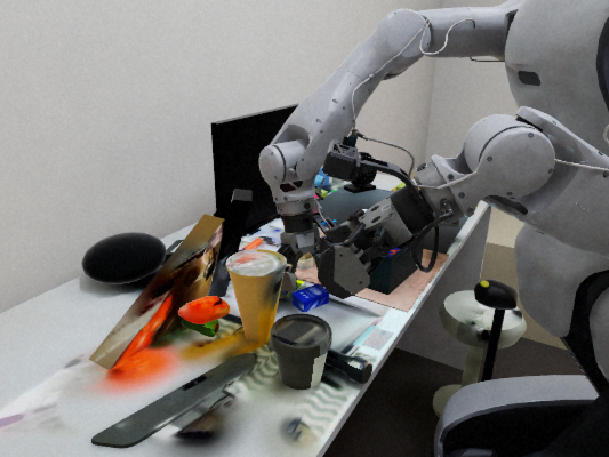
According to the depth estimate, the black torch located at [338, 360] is 0.746 m from the camera.
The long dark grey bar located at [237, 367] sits 0.758 m from the camera.
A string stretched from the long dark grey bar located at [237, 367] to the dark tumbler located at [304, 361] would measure 0.131 m.
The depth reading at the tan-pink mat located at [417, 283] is 1.027 m.
